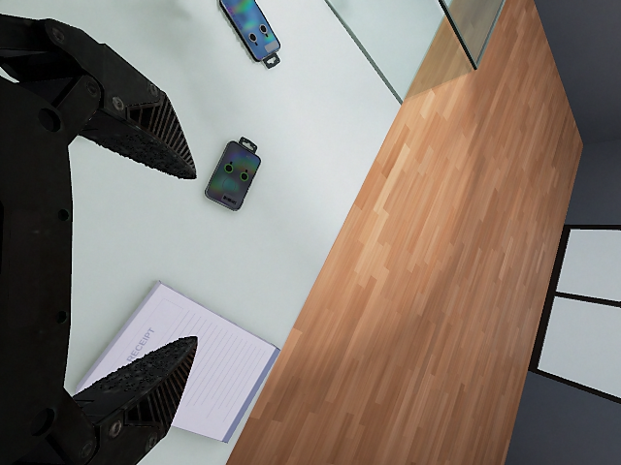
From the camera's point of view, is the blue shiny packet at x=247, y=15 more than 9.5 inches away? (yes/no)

yes

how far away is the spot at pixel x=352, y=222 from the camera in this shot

about 161 centimeters

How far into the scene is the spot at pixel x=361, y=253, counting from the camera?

about 165 centimeters

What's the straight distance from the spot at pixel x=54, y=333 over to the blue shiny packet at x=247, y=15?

about 49 centimeters

